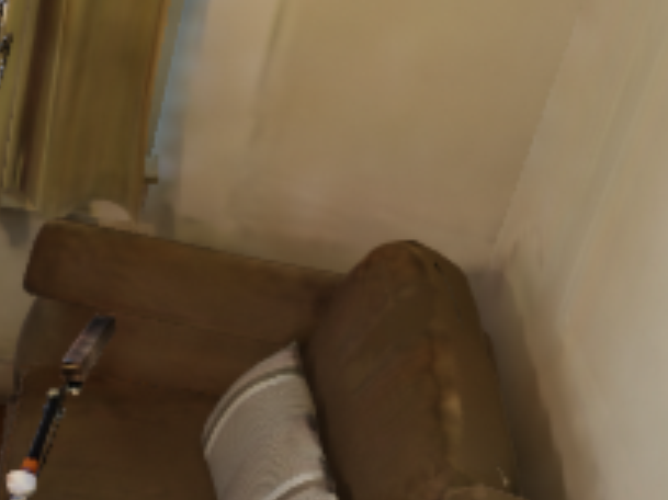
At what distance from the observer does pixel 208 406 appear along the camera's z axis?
3772mm

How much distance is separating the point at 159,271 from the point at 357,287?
42.6 centimetres

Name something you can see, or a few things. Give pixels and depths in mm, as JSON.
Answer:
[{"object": "striped pillow", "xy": [287, 481], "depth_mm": 3290}]

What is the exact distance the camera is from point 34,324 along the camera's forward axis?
3.761 m

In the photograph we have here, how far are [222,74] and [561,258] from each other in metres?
0.842

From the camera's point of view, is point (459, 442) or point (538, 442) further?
point (538, 442)

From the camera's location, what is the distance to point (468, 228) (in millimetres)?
4113

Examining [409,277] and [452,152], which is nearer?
[409,277]

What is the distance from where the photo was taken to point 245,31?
146.59 inches

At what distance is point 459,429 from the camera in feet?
10.703

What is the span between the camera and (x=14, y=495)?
237.0 cm

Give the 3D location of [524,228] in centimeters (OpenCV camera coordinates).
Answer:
(43.6, -4.9, 395.3)

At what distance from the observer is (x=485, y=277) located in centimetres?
419.1

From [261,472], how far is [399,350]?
1.227 feet

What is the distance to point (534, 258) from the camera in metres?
3.862

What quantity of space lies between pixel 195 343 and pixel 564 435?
82.6 cm

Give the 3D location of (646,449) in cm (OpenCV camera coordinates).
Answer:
(56.4, 35.9, 314.7)

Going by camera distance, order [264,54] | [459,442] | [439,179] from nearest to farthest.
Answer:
[459,442] → [264,54] → [439,179]
